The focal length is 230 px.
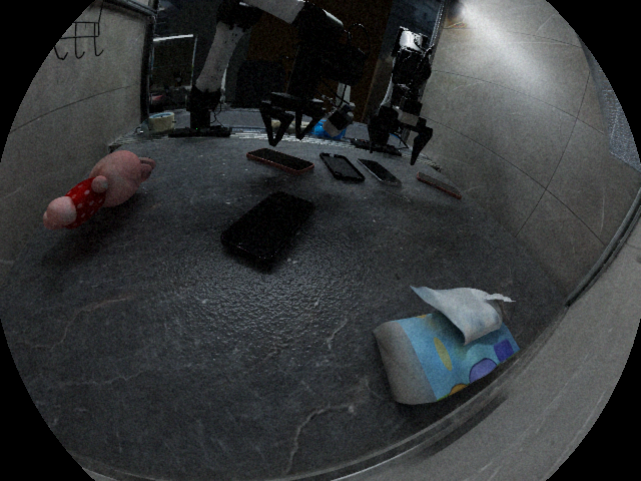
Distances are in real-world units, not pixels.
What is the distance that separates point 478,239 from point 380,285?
0.319 meters

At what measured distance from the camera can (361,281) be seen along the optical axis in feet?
0.849

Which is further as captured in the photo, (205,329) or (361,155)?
(361,155)

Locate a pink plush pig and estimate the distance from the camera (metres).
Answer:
(125, 179), 0.231 metres

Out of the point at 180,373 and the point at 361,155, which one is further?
the point at 361,155

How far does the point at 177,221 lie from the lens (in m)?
0.270

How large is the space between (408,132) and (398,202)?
0.794 metres

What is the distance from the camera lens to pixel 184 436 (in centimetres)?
9.9

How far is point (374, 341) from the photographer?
200 mm

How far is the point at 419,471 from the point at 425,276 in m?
0.240

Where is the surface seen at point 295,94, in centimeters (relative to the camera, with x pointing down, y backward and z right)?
(-26.8, -35.7, -4.5)

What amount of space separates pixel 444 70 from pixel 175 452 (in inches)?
50.98

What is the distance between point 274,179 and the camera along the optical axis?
16.29 inches

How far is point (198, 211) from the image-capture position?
0.296 meters

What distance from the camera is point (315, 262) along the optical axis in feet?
0.881

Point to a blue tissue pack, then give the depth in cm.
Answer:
(416, 352), 14.1 cm

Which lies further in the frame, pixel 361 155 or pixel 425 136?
pixel 361 155

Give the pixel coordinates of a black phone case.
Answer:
[342, 164]

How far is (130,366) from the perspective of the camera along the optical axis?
122 millimetres

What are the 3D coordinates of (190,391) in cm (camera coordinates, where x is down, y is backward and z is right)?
(11.7, -12.8, -10.0)
